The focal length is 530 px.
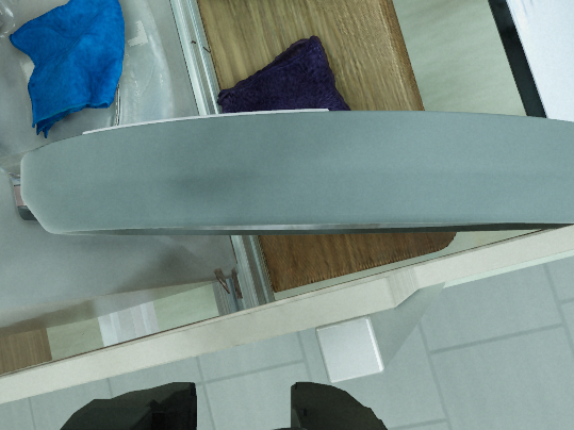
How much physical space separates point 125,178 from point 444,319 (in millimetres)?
1219

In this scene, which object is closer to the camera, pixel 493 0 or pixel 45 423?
pixel 493 0

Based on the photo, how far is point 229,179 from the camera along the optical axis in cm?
12.6

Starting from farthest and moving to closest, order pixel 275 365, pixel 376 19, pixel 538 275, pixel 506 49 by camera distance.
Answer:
pixel 275 365 > pixel 538 275 > pixel 376 19 > pixel 506 49

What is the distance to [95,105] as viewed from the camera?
41.3cm

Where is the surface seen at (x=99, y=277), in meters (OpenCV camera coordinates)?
(-0.100, 0.033, 0.282)

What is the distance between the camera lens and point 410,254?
1.442 ft

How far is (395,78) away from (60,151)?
0.353 metres

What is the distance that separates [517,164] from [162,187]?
0.285 feet

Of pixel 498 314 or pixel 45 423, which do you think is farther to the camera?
pixel 45 423

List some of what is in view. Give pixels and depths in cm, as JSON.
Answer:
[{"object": "blue cloth", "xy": [84, 70], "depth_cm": 39.6}, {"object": "washing machine door", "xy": [185, 171], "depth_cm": 12.8}]

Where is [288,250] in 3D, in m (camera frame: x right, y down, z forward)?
(0.001, 0.032, 0.475)

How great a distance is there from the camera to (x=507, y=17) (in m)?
0.339

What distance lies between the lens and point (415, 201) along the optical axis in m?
0.127

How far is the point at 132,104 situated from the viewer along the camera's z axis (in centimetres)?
42.4

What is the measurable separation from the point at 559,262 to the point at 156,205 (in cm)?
122.8

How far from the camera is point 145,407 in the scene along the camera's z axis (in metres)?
0.095

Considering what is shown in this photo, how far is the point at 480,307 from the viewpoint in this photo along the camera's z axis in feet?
4.029
